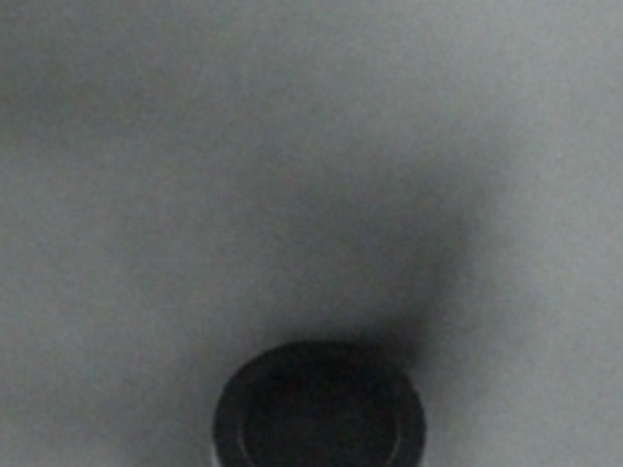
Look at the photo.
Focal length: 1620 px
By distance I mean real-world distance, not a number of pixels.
<question>How far are point x=536, y=115 and point x=603, y=229 from each other?</question>
<answer>1.0 cm</answer>
<question>Next, the distance between point x=520, y=9 and point x=3, y=380.
A) 7.3 cm B) 12.6 cm C) 2.5 cm D) 4.2 cm</question>
<answer>D</answer>
<question>Let me know the depth of point x=534, y=465.
A) 5.5 cm B) 11.0 cm C) 1.3 cm D) 2.7 cm</question>
<answer>B</answer>
